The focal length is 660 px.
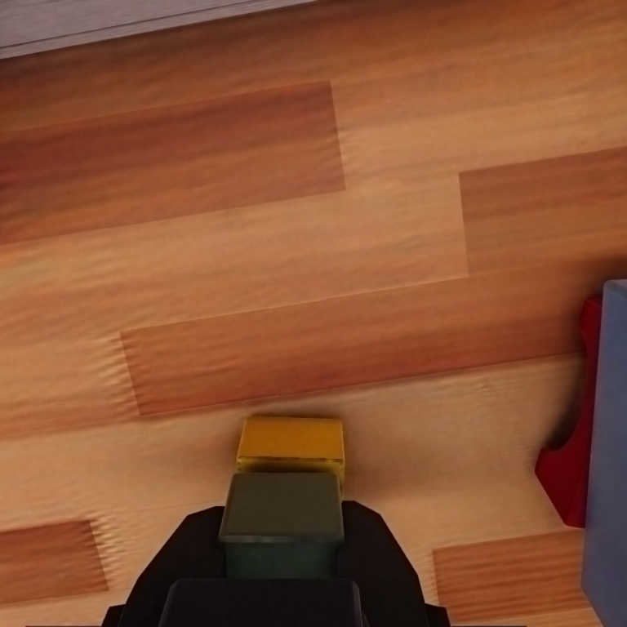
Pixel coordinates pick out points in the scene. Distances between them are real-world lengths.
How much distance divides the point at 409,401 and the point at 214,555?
0.268 feet

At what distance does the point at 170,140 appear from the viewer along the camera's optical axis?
0.598 ft

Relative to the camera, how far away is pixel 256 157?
7.22 inches

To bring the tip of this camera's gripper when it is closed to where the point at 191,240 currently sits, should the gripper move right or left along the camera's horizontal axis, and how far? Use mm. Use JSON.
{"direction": "left", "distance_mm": 28}

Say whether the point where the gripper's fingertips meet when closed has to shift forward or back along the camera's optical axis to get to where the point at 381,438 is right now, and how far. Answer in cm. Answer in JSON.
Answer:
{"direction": "forward", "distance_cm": 3.6}

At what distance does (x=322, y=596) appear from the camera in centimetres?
9.6

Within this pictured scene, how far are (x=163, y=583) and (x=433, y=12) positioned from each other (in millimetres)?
153

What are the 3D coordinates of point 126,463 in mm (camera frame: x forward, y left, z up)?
(209, 59, -48)

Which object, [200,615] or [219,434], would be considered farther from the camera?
[219,434]

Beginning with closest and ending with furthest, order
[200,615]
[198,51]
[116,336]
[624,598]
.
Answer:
[200,615], [624,598], [198,51], [116,336]

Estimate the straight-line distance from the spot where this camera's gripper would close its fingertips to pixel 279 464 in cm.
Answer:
1.9

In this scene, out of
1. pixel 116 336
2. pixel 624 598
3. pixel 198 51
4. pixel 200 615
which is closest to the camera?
pixel 200 615

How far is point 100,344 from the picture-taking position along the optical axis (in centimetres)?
19.9

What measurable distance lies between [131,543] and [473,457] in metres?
0.115

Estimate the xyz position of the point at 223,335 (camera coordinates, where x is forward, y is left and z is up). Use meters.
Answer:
(0.198, 0.027, -0.007)

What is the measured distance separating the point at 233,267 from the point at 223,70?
5.4 cm

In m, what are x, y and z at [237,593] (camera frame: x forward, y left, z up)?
(0.097, 0.011, -0.041)

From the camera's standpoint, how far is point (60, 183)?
186 mm

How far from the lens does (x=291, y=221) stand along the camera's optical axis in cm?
18.8

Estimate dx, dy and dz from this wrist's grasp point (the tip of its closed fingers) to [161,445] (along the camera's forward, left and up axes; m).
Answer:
(0.037, 0.041, 0.017)

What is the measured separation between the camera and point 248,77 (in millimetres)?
178

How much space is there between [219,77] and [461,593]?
7.12 inches

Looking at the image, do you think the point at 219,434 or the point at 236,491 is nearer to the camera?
the point at 236,491

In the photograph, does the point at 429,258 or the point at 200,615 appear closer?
the point at 200,615

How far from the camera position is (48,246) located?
0.625 ft

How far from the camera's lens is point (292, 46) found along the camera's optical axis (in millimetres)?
175

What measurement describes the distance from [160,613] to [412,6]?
15.6 centimetres
